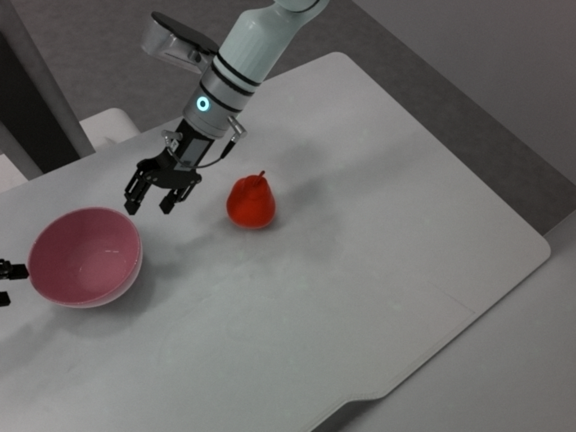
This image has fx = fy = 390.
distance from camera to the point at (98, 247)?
About 60.3 centimeters from the camera.
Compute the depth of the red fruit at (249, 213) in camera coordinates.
About 59.2 centimeters from the camera.
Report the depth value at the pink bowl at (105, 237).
Looks like 60.2 centimeters.
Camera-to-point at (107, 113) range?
Depth: 130.7 centimeters.
